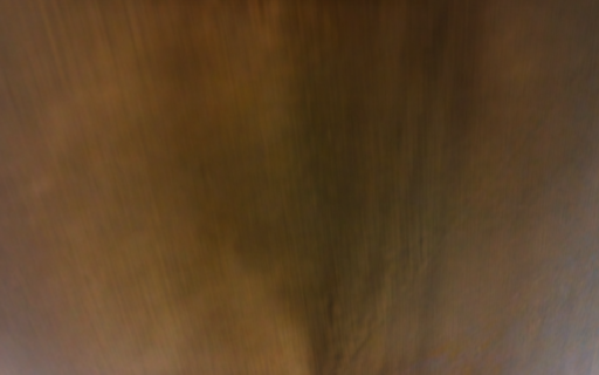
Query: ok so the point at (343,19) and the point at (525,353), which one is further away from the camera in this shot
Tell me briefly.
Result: That's the point at (525,353).
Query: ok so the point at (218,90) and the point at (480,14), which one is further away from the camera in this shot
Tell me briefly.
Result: That's the point at (480,14).
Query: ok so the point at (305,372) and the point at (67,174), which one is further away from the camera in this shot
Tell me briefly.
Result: That's the point at (305,372).
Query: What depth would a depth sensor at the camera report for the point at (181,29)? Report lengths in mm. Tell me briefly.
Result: Looks like 101 millimeters.
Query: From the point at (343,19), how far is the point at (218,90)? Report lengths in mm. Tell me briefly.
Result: It's about 43 millimeters.
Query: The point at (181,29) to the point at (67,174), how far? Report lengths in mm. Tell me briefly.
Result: roughly 47 millimeters
